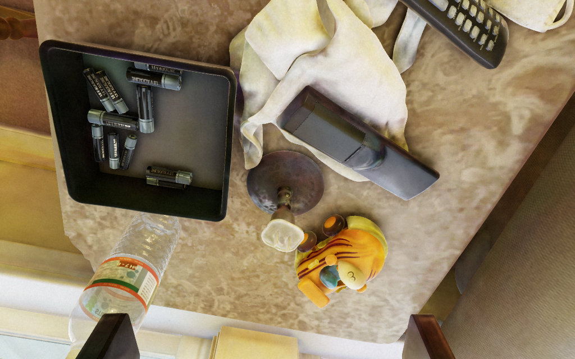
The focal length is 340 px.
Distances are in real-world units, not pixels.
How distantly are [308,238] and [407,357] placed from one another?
1.065 ft

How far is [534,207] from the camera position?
377 mm

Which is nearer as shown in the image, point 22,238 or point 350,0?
point 350,0

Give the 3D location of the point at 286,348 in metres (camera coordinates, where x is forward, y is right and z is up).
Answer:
(0.623, -0.002, -0.310)

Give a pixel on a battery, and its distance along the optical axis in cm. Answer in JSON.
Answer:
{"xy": [120, 108], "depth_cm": 34.9}

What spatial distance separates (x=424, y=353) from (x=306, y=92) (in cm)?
24.7

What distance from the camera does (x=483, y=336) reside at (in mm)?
423

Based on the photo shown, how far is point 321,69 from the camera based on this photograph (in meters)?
0.285

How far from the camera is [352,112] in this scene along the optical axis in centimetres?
33.0

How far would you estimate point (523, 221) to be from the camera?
0.388m

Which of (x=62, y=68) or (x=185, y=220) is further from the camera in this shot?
(x=185, y=220)

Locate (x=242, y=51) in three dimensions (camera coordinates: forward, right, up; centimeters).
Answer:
(30.8, -4.1, 11.6)

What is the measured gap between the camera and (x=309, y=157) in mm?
392

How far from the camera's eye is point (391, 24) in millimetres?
315

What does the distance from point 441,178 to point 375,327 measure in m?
0.290

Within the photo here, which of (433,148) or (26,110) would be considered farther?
(26,110)

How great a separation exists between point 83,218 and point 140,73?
23.6 cm

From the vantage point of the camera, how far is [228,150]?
1.084 ft
